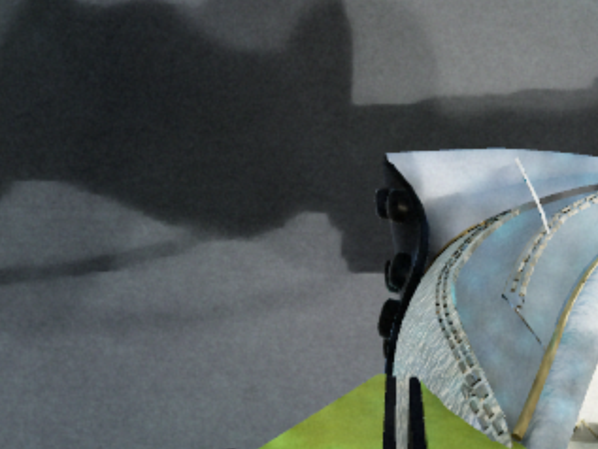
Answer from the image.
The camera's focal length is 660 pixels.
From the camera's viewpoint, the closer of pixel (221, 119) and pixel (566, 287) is pixel (566, 287).
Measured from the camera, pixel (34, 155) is 373 mm away.
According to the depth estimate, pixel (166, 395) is 392 mm from the camera.
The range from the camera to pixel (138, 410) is 396 mm.
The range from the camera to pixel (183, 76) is 352 mm.
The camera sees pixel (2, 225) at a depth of 385 mm.
